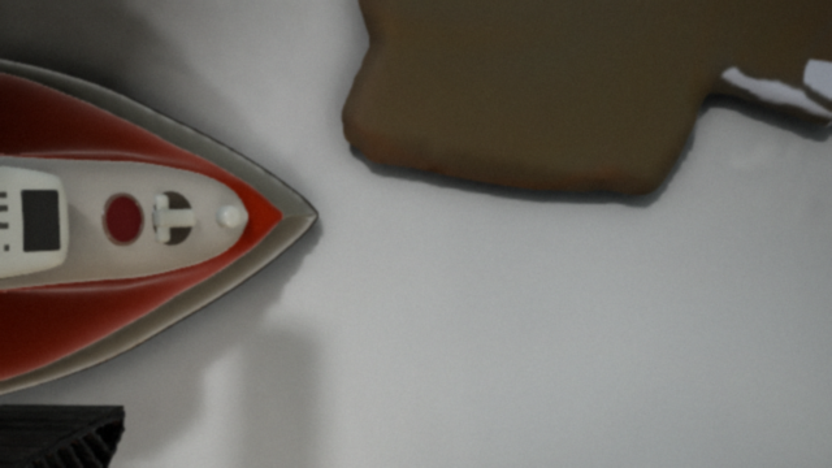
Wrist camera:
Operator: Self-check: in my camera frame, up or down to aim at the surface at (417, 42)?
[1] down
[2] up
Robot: [2]
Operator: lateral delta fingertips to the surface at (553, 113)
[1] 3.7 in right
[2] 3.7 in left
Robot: [1]
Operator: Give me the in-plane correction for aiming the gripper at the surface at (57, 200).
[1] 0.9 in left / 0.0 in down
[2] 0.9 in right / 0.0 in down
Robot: [1]
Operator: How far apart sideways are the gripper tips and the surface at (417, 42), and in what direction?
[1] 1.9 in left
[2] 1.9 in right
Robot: [2]
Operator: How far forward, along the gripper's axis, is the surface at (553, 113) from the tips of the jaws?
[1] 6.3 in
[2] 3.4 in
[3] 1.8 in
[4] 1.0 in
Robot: [1]
